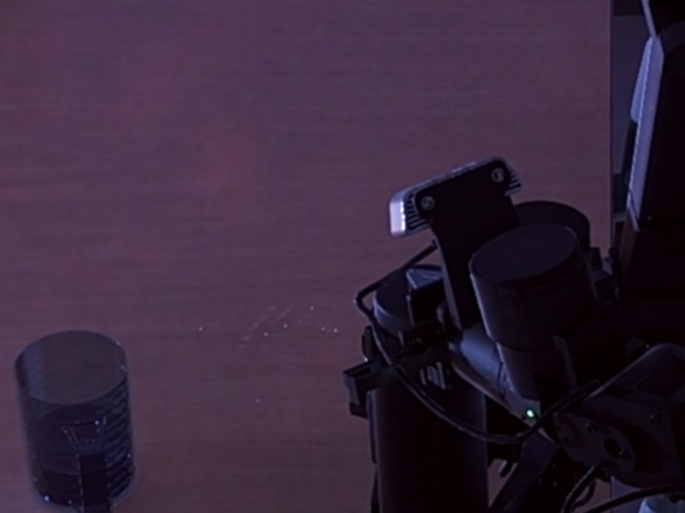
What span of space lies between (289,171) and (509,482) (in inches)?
21.48

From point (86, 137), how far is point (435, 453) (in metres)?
0.675

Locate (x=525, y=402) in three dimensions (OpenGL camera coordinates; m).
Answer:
(0.099, -0.079, -2.333)

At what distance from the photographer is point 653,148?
262.0 cm

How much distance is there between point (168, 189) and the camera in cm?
308.8

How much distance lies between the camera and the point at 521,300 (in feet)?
7.504

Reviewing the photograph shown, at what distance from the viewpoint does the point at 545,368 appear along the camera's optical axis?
2.304 m

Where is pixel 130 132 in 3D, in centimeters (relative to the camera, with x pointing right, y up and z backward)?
(-15.4, 9.0, -314.3)

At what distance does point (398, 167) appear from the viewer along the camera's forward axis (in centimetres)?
309.5

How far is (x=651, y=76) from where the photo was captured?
2.615 meters

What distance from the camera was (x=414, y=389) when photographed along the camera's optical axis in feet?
7.807

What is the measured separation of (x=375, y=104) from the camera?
315.6cm

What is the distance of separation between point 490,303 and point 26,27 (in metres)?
1.021

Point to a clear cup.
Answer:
(91, 480)

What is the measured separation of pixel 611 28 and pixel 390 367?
86.9 cm

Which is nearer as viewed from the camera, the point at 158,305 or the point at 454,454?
the point at 454,454

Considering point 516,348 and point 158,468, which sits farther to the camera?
point 158,468

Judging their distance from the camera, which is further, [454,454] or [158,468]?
[158,468]
